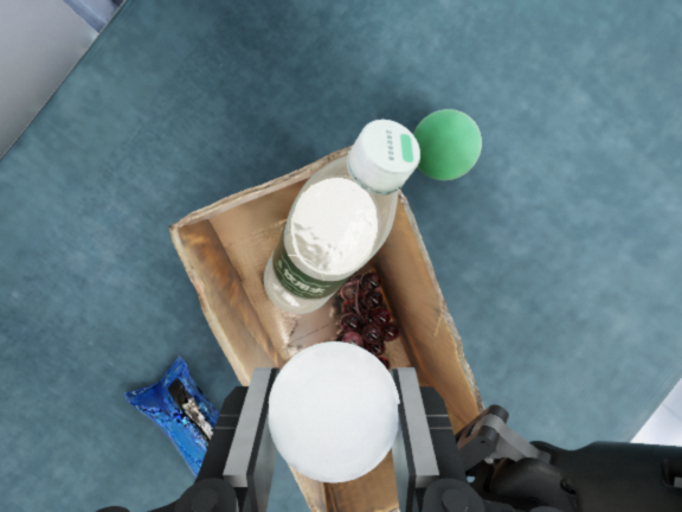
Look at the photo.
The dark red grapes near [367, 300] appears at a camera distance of 40.3 cm.
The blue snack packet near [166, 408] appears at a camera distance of 39.0 cm.
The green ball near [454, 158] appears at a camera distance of 37.2 cm.
